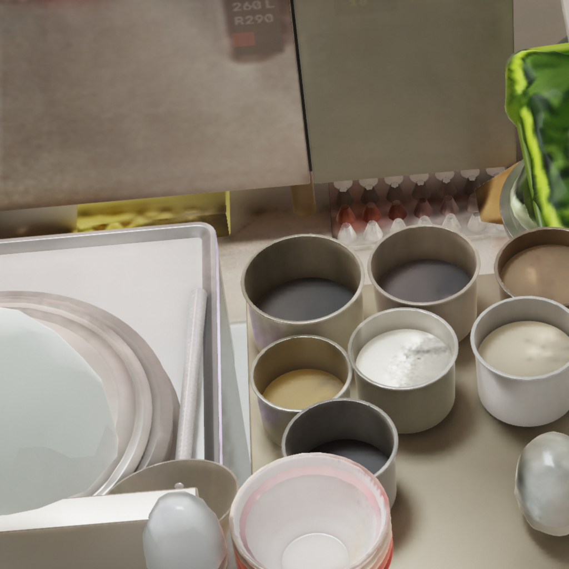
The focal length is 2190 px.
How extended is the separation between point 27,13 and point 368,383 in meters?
1.27

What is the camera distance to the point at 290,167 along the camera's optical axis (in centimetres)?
388.2

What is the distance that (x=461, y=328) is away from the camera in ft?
8.91

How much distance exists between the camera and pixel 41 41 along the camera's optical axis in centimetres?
365.6

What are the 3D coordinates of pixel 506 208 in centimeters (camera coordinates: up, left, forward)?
(12.5, -36.3, 358.9)

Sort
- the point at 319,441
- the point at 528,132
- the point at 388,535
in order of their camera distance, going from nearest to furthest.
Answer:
the point at 388,535, the point at 319,441, the point at 528,132

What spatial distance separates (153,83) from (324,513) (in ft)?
4.71

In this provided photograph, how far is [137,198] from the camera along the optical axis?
154.52 inches

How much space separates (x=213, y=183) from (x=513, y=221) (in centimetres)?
58.5

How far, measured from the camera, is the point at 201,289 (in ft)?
9.46

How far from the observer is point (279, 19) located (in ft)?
11.94

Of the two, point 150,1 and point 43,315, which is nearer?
point 43,315

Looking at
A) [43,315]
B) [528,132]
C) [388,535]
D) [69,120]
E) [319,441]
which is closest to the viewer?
[388,535]

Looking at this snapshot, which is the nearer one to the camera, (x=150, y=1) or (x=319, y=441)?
(x=319, y=441)

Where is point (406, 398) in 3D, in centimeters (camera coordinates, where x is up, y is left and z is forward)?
(-13.4, -14.4, 258.6)

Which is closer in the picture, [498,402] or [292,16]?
[498,402]

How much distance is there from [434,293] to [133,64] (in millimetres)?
1122

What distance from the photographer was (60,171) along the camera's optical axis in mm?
3871

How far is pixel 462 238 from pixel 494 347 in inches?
6.35

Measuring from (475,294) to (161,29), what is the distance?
112.0 centimetres

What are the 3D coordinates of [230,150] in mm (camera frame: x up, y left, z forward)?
(236, 94, 3848)

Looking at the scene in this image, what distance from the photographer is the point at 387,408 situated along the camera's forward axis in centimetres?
260.8

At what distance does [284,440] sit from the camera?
252.6cm
